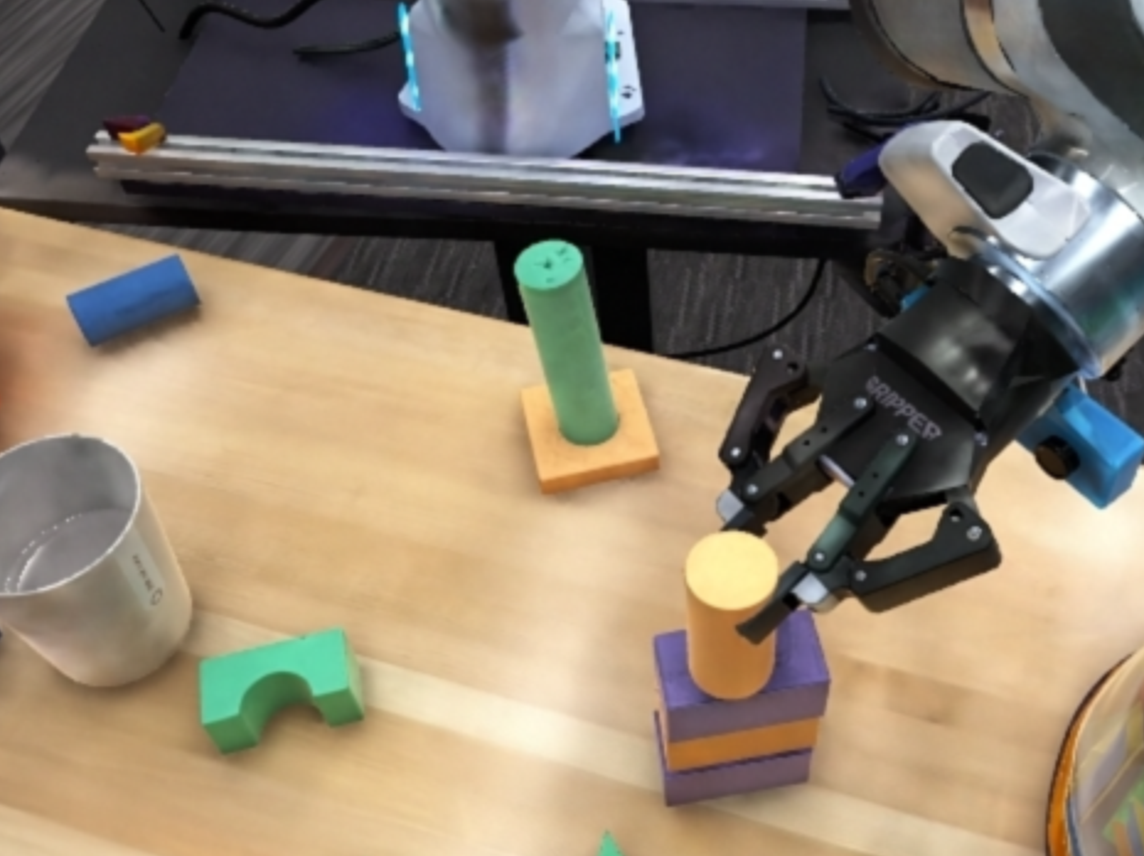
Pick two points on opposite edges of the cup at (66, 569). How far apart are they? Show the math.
True size ≈ 9.7 cm
Edge pixels: (13, 632), (142, 482)
Apparent size = √((142 - 13)² + (632 - 482)²) = 198 px
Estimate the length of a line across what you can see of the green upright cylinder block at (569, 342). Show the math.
True size ≈ 3.7 cm
Edge pixels: (536, 350), (599, 336)
Apparent size = √((599 - 536)² + (350 - 336)²) = 65 px
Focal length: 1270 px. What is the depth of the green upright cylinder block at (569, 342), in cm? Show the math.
Depth = focal length × true size / apparent size = 1270 × 3.7 / 65 = 72.3 cm
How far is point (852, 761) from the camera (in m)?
0.669
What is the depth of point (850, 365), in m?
0.540
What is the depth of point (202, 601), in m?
0.735
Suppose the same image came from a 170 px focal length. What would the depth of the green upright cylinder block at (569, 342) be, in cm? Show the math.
Depth = focal length × true size / apparent size = 170 × 3.7 / 65 = 9.7 cm
